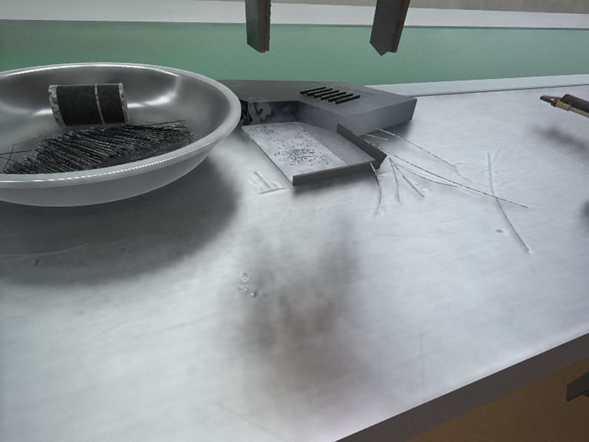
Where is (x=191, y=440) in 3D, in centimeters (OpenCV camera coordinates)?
(-3.3, 7.0, 11.6)

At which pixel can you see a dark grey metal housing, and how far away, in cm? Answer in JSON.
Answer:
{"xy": [353, 111], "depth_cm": 30.4}

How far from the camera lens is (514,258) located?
200 mm

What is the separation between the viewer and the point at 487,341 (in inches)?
6.11

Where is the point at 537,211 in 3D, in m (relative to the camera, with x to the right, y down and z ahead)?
(0.162, -0.006, 0.241)

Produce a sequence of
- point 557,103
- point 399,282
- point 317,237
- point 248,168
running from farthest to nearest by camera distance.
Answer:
point 557,103 → point 248,168 → point 317,237 → point 399,282

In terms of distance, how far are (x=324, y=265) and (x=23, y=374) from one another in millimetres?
129

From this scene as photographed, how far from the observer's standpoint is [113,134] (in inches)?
10.46

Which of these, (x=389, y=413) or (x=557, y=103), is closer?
(x=389, y=413)

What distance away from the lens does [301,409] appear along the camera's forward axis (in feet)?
0.415

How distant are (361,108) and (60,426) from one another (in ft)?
0.941

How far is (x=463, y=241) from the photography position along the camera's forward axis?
0.210 meters

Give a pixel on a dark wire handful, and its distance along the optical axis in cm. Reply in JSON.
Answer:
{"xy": [94, 136], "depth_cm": 26.1}

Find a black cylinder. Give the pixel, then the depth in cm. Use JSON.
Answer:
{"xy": [88, 104], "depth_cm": 26.8}

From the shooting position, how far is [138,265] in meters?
0.175

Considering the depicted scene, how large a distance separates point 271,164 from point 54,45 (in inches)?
17.03

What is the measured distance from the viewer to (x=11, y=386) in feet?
0.411

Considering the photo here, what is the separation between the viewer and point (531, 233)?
0.221 m

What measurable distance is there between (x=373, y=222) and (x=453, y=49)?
2.030 ft

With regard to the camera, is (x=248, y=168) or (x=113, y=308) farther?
(x=248, y=168)

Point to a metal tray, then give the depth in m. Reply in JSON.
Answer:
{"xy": [330, 156], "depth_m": 0.277}
